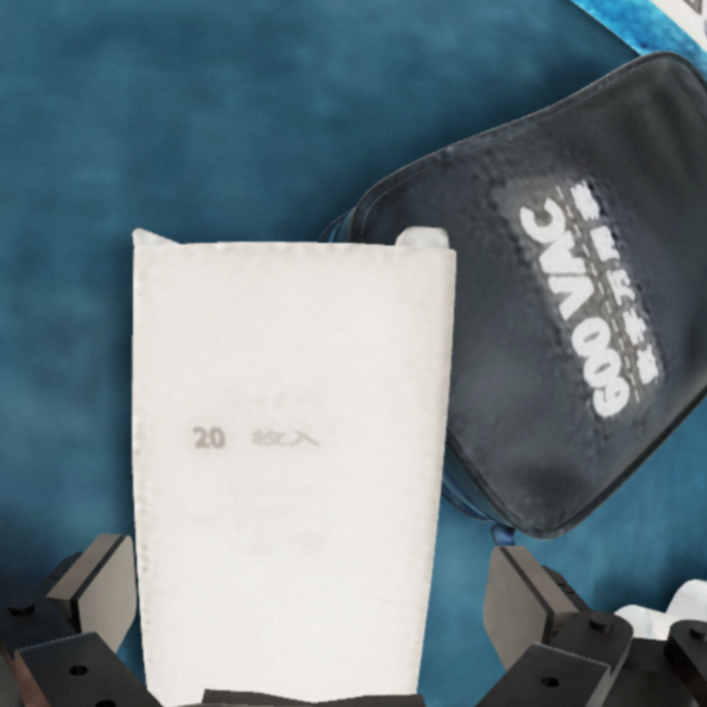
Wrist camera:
(1) What depth does the camera see the white box seen at (229, 426) at, in m? Answer in a sentence.
Solution: Along the camera's viewing axis, the white box seen at (229, 426) is 0.143 m out.
(2) What depth does the camera see point (353, 692) at, in m? Answer in a sentence.
Solution: Along the camera's viewing axis, point (353, 692) is 0.151 m out.
(3) What depth does the camera see point (446, 478) at, in m? Answer in a sentence.
Solution: Along the camera's viewing axis, point (446, 478) is 0.195 m out.
(4) What depth does the camera see point (442, 413) at, in m? Answer in a sentence.
Solution: Along the camera's viewing axis, point (442, 413) is 0.146 m out.
(5) What depth does the camera see point (611, 258) at, in m? Answer in a sentence.
Solution: Along the camera's viewing axis, point (611, 258) is 0.190 m out.
(6) What depth does the camera see point (538, 393) at, in m? Answer in a sentence.
Solution: Along the camera's viewing axis, point (538, 393) is 0.177 m out.
(7) Farther one, point (217, 531) or point (96, 604)? Answer in a sentence.
Solution: Of point (217, 531) and point (96, 604), the more remote from the camera is point (217, 531).
